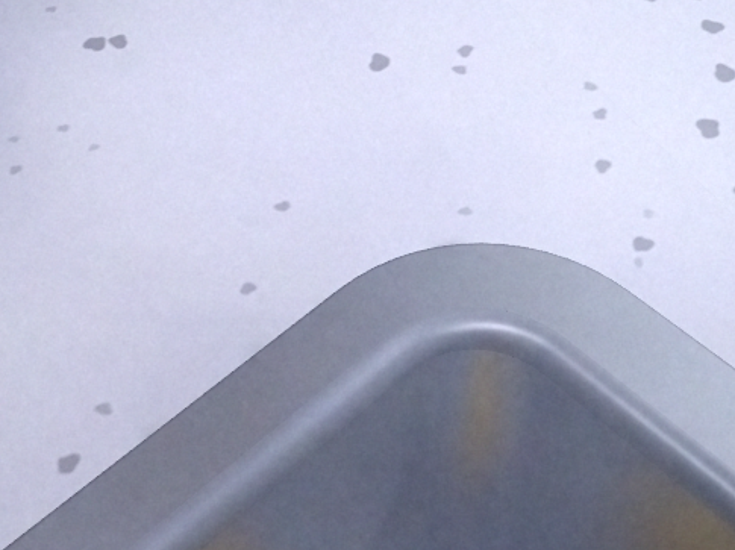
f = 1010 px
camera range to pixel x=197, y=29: 0.167 m.
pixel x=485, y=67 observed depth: 0.159 m.
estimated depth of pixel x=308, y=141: 0.152 m.
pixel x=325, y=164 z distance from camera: 0.149 m.
